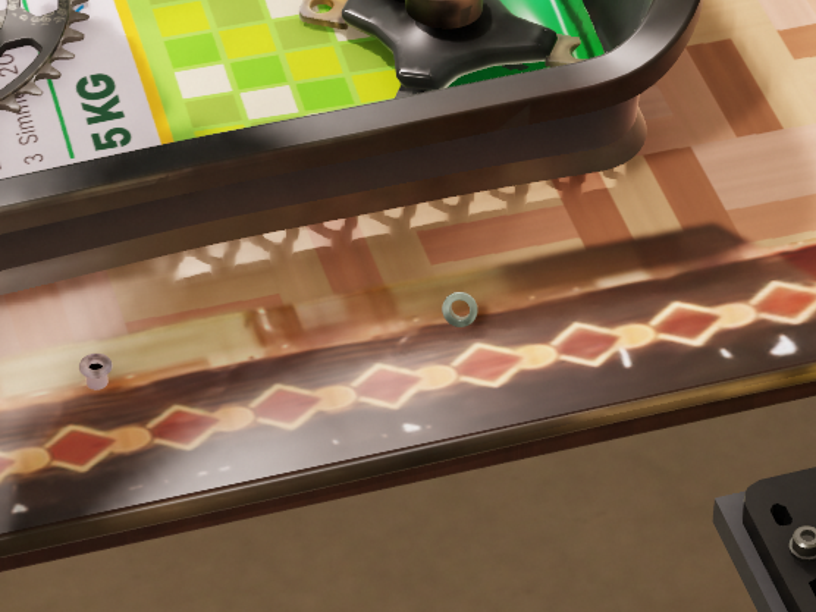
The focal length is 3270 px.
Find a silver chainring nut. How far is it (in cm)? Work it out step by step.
Pixel: (90, 367)
Edge pixels: (96, 353), (96, 390)
Span in the image = 390 - 353 = 37 px
Real span ≈ 1.3 cm
Depth = focal length × real span / span in the image = 3270 × 1.3 / 37 = 114.9 cm
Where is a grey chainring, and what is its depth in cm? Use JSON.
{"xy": [27, 24], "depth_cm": 129.2}
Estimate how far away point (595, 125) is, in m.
1.230
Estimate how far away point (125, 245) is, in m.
1.195
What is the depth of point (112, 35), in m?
1.295
